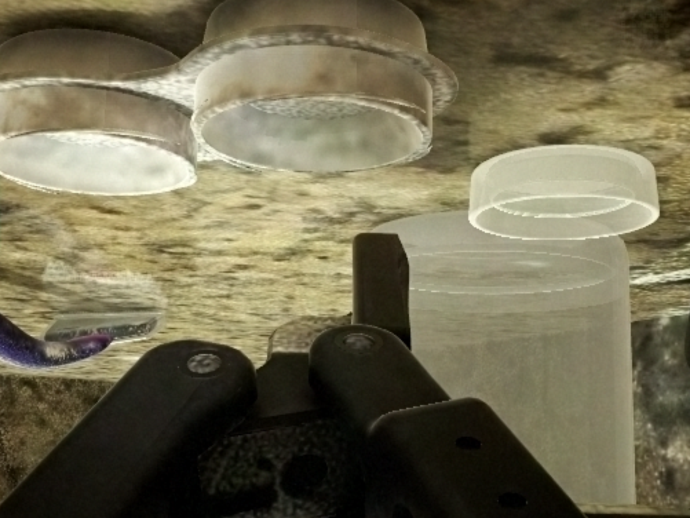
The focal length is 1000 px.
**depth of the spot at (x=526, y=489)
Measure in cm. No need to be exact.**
9 centimeters

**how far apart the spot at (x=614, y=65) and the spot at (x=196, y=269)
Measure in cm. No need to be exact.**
16 centimeters

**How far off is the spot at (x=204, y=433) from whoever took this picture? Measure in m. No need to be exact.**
0.11 meters

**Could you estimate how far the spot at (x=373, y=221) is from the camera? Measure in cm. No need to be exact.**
21 centimeters

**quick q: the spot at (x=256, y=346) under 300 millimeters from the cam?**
nope

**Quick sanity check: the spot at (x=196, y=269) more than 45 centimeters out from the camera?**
nope

